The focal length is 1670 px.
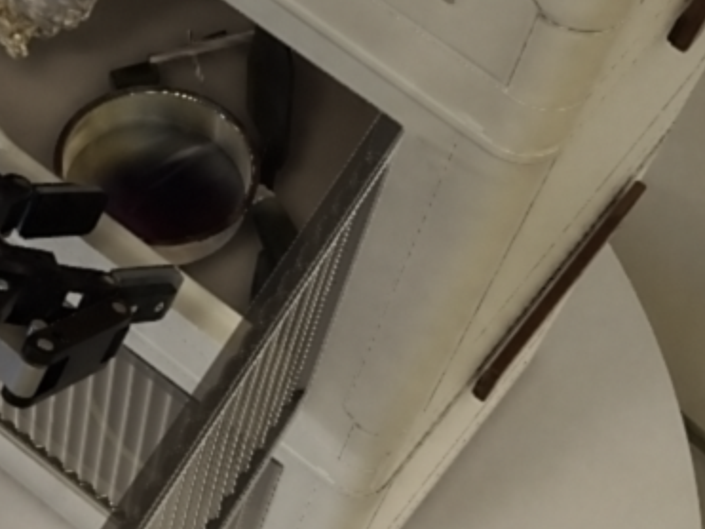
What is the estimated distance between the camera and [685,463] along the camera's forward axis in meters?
1.070

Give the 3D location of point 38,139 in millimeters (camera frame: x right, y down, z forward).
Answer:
(-146, -58, 773)

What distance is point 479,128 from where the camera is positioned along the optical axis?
49.1 centimetres

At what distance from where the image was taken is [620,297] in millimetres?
1124

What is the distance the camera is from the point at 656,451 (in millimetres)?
1070

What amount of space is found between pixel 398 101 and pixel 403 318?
4.29 inches

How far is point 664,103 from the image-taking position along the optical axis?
2.421 ft

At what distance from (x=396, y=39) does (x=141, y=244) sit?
0.254 m

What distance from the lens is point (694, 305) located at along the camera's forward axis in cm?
117.8

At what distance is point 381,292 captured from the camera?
23.15 inches

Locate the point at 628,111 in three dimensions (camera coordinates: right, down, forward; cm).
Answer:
(10.2, -5.7, 62.0)

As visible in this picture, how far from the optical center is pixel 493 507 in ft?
3.376

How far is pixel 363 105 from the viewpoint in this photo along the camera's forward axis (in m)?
0.816

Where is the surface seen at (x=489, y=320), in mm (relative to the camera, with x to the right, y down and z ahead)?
(55, 23, 672)

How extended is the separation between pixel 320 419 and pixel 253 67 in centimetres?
20.0
